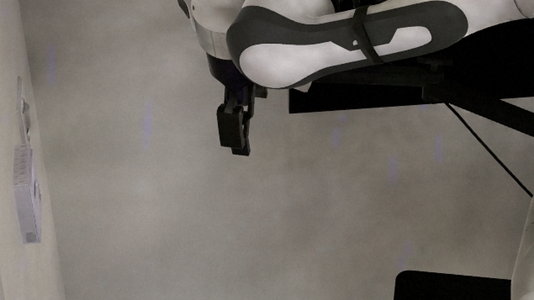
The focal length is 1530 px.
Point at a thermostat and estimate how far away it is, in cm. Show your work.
Position in the image: (32, 202)
Endpoints: (19, 144), (35, 243)
Span in the image = sqrt((35 - 19)^2 + (243 - 144)^2) = 100 px
Physical span ≈ 14.0 cm
Distance from the camera = focal length * physical span / span in the image = 1530 * 14.0 / 100 = 214.2 cm
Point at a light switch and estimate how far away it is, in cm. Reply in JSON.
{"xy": [24, 112], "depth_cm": 219.3}
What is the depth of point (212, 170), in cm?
256.0
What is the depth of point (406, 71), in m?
2.120
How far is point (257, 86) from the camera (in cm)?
189.9
